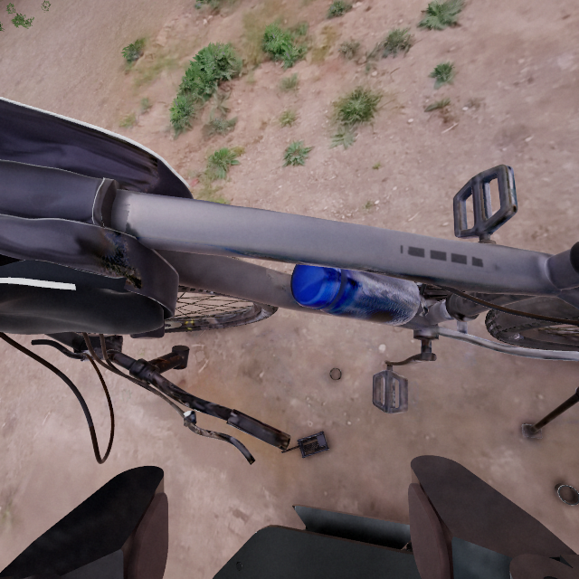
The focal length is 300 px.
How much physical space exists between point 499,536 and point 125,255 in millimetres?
242

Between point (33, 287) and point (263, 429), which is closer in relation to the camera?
point (33, 287)

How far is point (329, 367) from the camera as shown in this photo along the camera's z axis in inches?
33.57

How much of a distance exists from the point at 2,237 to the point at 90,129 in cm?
11.6

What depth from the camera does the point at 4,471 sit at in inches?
46.31

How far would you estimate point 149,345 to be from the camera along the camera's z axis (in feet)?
3.662

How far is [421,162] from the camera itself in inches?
38.29

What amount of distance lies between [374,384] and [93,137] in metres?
0.690

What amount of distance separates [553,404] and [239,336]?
839 mm

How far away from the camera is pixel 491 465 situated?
2.204 feet

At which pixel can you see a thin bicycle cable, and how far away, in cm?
(123,374), 45.7 cm

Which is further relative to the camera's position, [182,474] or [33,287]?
[182,474]

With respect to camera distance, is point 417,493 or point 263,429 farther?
point 263,429

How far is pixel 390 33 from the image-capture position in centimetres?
114.8

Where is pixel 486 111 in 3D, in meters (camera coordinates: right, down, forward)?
(0.627, -0.566, 0.941)

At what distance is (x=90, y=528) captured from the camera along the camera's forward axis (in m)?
0.091

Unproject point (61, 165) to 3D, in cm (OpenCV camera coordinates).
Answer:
(-17.7, -9.7, 23.1)

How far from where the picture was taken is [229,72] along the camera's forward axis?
4.686 feet
